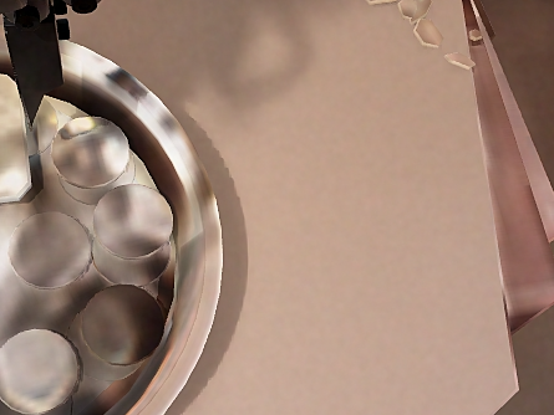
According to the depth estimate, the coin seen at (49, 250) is 25.9 cm from the camera.
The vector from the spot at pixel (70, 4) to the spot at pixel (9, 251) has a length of 9.7 cm.
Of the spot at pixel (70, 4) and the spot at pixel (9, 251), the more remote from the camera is the spot at pixel (9, 251).
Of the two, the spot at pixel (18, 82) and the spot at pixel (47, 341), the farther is the spot at pixel (47, 341).
